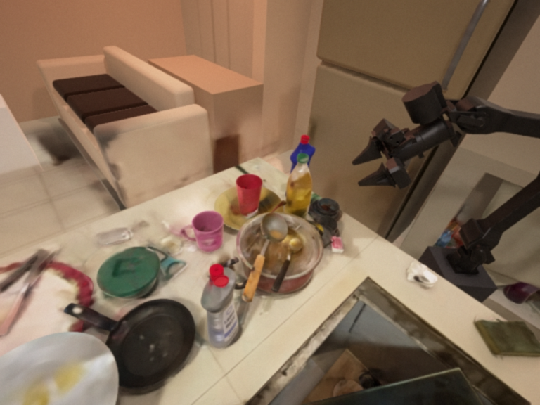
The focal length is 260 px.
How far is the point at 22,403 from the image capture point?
0.409 meters

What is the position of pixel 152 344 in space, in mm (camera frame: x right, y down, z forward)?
(-252, 304, 562)

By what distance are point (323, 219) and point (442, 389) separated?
0.500 m

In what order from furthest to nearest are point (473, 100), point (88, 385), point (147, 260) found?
point (147, 260), point (473, 100), point (88, 385)

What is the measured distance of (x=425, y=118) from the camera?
1.737 ft

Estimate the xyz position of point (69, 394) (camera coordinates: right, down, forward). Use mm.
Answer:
(-322, 307, 422)

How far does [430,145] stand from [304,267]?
39.3 cm

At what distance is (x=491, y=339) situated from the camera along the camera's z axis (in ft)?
1.984

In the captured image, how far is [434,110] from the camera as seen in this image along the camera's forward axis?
0.518m

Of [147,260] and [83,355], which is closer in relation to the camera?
[83,355]

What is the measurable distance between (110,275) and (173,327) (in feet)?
0.638

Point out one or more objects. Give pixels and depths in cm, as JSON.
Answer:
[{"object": "knife", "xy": [7, 326], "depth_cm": 56.2}, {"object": "grey cleaner bottle", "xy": [221, 328], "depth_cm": 51.8}, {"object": "small black frying pan", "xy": [171, 339], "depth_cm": 57.2}, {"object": "ladle", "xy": [273, 233], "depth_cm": 73.1}, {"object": "red cup", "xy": [247, 203], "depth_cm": 83.3}, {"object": "pink mug", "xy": [212, 241], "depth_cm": 72.9}]

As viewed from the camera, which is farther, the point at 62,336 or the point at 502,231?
the point at 502,231

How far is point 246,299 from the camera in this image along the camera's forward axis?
53.0cm

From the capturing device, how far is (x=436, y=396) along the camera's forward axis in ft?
1.581

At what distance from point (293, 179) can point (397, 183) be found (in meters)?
0.281

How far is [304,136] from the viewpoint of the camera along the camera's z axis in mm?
835

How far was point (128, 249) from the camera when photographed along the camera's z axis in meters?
0.678
